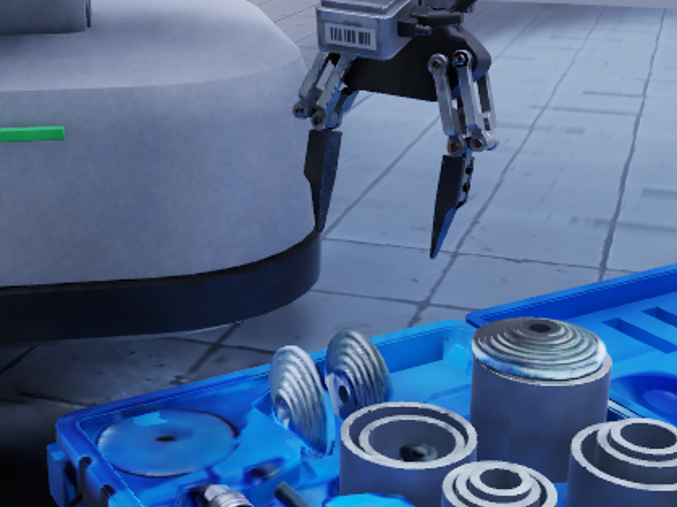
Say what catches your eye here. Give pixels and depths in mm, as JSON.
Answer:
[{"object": "press sleeve", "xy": [461, 493], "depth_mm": 629}, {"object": "stepped disc", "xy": [579, 352], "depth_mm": 731}]

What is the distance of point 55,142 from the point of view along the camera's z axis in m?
0.813

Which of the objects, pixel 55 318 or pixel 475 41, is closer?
pixel 475 41

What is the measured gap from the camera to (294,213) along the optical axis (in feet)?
3.046

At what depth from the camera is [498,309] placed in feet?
3.107

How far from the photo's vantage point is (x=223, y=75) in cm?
85.7

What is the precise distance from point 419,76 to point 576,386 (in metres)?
0.228

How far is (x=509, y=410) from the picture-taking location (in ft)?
2.384

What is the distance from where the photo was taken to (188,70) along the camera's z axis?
0.849 m

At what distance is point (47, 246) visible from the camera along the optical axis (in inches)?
32.96

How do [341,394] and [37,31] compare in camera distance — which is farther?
[37,31]

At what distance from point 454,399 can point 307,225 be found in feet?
0.730

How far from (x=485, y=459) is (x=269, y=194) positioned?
0.275 meters

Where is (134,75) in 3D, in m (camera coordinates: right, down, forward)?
(-0.150, -0.132, 0.832)

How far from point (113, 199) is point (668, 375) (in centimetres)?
44.2

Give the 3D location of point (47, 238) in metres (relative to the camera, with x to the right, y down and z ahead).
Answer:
(-0.216, -0.011, 0.835)

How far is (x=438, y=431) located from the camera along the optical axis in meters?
0.732
